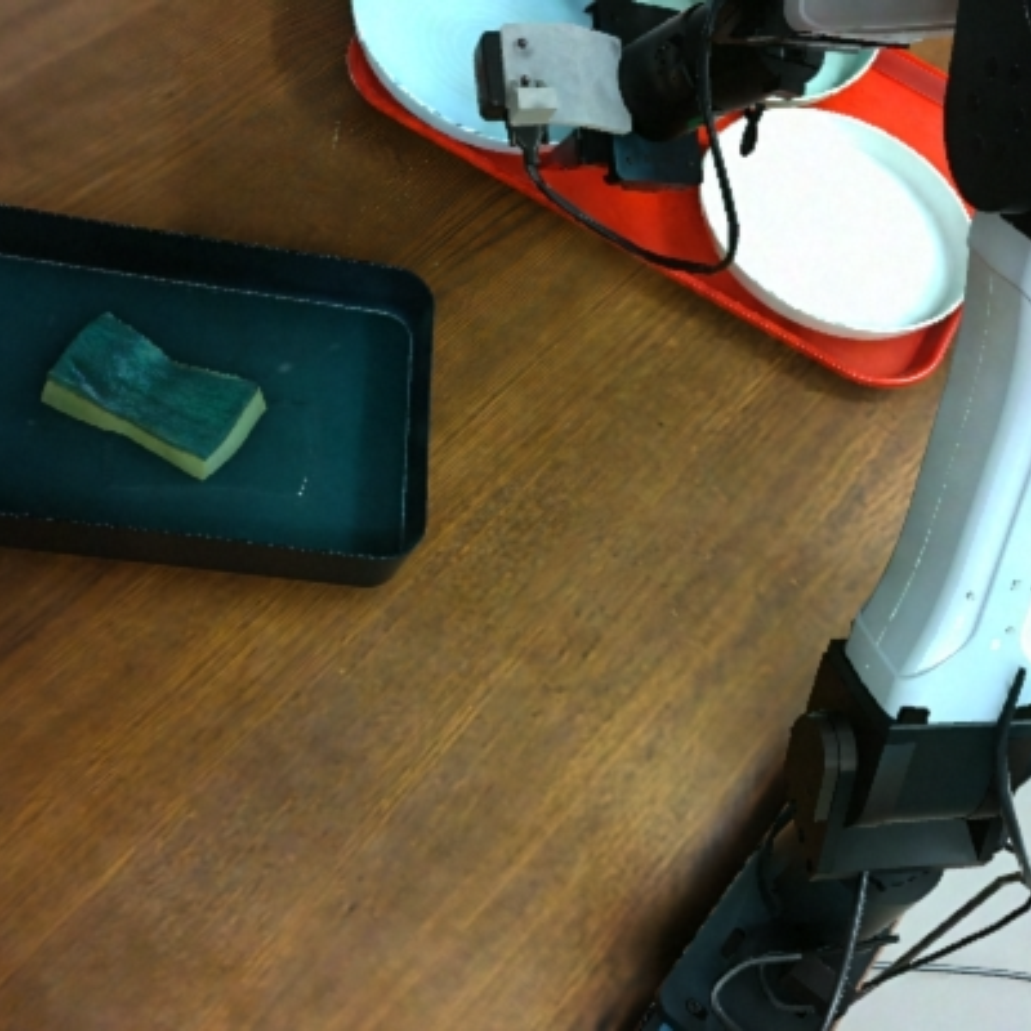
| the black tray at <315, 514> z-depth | 77.9 cm |
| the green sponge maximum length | 9.8 cm |
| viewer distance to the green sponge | 77.6 cm |
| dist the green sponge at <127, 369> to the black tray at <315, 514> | 11.8 cm |
